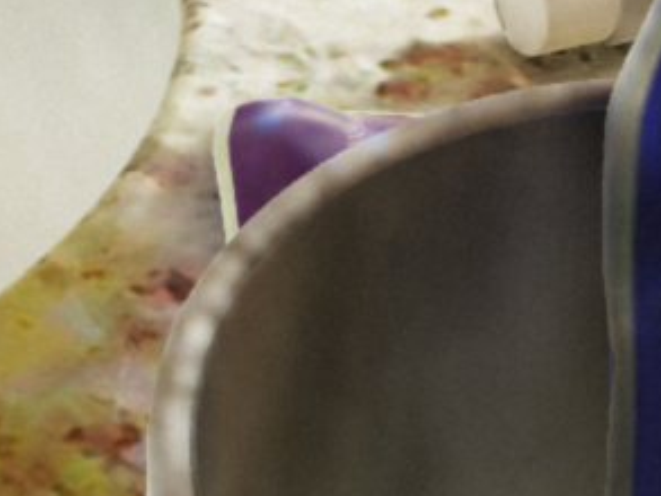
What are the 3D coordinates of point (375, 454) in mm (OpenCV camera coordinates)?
(4, 19, 167)

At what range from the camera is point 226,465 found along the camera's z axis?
0.142 m

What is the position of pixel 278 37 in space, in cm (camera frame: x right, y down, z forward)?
(-1.0, -4.1, 35.9)

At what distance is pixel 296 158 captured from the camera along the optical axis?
28.7cm

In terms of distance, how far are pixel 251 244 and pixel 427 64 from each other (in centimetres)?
22.4

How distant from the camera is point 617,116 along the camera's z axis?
13.9 cm

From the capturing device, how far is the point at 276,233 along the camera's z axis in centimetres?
13.4

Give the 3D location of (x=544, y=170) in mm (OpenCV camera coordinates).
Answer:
(18, -7, 151)

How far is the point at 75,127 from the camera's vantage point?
0.471m

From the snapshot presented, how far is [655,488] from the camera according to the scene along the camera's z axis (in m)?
0.147

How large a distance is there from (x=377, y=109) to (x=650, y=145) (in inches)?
8.05

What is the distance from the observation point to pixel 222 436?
13.9 cm

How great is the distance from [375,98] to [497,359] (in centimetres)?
18.0

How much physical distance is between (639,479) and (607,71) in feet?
0.696

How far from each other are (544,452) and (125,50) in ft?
1.003

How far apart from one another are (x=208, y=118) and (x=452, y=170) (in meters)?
0.193

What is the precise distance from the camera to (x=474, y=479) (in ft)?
0.581

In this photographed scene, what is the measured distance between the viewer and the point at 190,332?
124mm
